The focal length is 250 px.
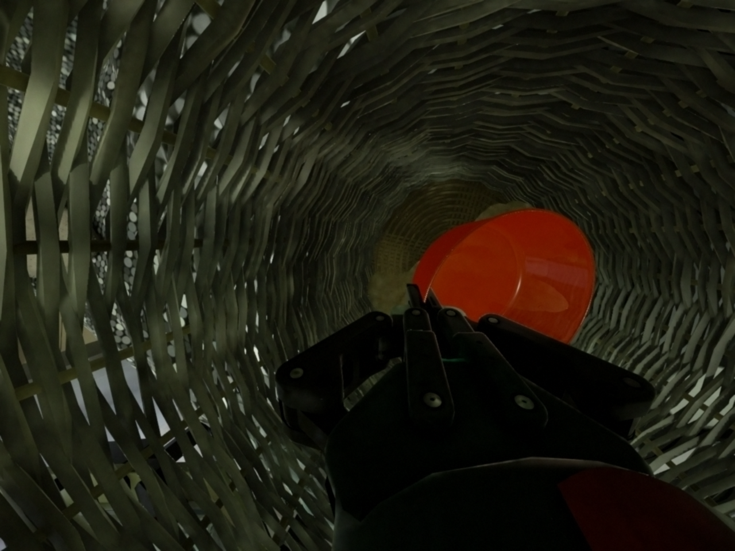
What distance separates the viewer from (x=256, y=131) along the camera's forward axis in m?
0.082

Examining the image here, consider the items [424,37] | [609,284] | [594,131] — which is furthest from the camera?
[609,284]

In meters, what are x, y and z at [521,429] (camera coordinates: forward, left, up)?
(0.067, -0.041, -0.041)

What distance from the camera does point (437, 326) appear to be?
0.125m

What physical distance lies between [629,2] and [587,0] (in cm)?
1.3

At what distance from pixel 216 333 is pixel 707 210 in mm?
225

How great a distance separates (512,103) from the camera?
0.121m

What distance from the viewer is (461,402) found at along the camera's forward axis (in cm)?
7.8

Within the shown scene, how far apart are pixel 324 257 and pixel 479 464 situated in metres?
0.142

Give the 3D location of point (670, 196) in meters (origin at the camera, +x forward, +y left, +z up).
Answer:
(0.124, -0.150, 0.039)

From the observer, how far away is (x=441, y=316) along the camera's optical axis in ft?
0.398

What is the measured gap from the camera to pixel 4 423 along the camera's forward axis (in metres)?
0.054

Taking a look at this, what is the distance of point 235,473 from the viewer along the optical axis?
9.7cm

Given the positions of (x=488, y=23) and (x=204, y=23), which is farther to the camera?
(x=204, y=23)

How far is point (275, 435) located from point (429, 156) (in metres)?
0.200

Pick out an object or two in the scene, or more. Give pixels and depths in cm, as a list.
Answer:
- wicker basket (382,182): 19.1 cm

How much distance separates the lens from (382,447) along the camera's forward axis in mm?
64

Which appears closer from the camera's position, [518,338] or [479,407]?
[479,407]
